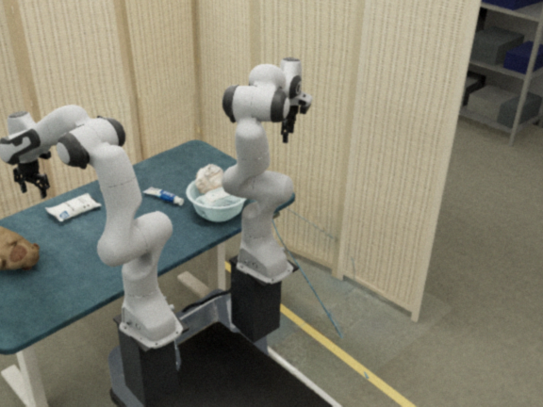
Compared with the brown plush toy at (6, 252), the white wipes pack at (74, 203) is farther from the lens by 0.36m.
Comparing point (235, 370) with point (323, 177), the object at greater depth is point (323, 177).
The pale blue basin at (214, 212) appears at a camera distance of 2.68m.
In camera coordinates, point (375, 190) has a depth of 3.19m.
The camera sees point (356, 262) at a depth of 3.48m.
